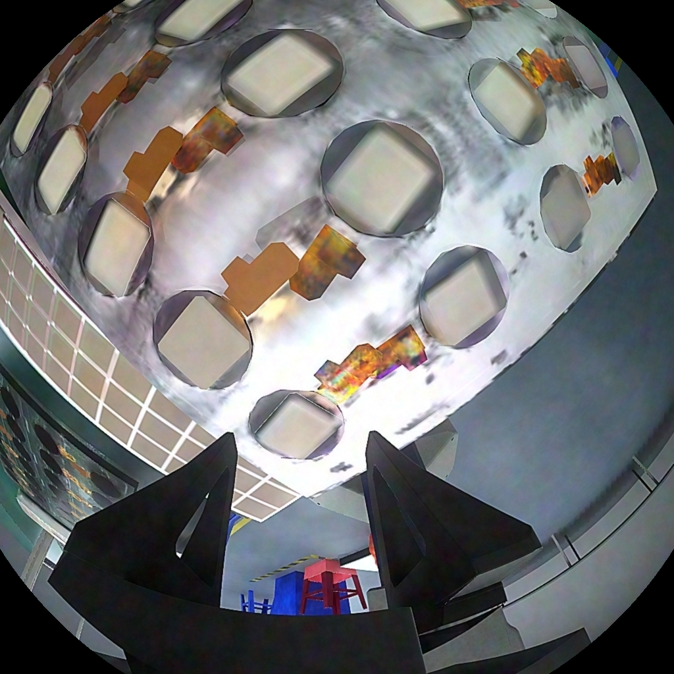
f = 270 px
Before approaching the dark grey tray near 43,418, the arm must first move 11 inches left and 2 inches down.
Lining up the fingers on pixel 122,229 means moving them 3 inches left and 4 inches up.
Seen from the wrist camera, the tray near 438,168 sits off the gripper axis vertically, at 4 inches up.
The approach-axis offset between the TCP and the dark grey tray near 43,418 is 2 inches.
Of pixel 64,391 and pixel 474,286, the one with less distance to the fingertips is pixel 474,286.
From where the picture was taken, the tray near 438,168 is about 3 inches away.
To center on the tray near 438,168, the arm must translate right.
